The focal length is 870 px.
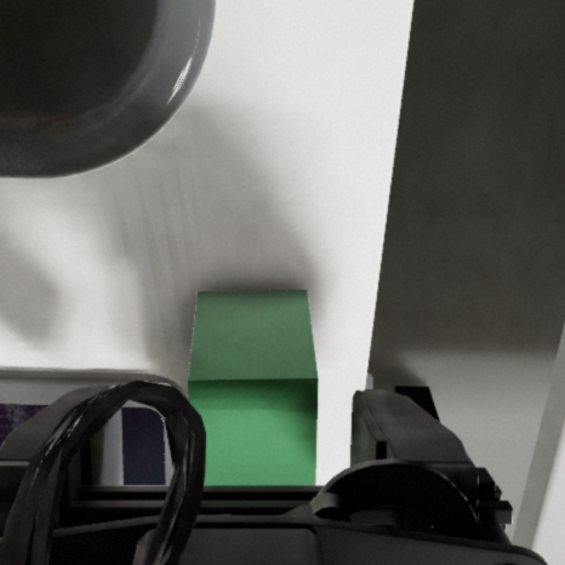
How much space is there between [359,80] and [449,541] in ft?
0.315

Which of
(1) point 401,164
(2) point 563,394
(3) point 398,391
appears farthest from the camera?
(3) point 398,391

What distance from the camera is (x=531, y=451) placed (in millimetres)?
938

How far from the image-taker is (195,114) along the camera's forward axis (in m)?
0.185

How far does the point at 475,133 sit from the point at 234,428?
639 mm

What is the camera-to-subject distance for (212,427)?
17.7 centimetres

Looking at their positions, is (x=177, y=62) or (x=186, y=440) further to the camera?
(x=177, y=62)

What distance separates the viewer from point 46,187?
0.191 metres

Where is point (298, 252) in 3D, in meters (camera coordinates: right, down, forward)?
(0.004, -0.007, 0.201)

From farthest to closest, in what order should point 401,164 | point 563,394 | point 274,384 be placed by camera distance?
1. point 401,164
2. point 563,394
3. point 274,384

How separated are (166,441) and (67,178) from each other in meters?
0.073

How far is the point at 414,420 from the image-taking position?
17.3 cm

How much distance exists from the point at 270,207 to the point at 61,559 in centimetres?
9.3

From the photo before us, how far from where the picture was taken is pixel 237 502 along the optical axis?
153 mm

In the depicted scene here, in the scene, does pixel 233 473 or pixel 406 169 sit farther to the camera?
pixel 406 169

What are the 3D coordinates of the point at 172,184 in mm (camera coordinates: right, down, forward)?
(-24, -22, 192)

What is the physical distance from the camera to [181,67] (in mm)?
175

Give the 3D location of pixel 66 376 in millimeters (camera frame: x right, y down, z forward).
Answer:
(-54, 23, 213)

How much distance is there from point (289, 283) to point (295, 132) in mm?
37

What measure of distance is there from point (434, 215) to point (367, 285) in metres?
0.614

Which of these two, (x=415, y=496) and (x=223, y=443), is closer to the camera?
(x=415, y=496)

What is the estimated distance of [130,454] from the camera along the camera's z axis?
222mm

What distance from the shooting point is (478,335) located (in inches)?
34.14
